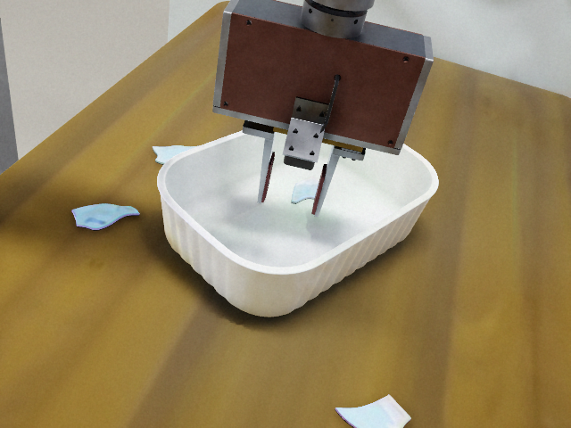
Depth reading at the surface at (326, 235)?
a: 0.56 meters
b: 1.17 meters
a
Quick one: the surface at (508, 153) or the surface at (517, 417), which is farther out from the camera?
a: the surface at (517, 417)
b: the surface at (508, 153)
b
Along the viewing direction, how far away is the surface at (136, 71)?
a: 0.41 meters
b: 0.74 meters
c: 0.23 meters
b
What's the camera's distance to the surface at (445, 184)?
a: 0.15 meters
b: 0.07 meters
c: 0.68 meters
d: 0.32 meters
c
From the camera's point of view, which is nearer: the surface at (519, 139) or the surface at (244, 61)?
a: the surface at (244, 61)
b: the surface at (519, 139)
a
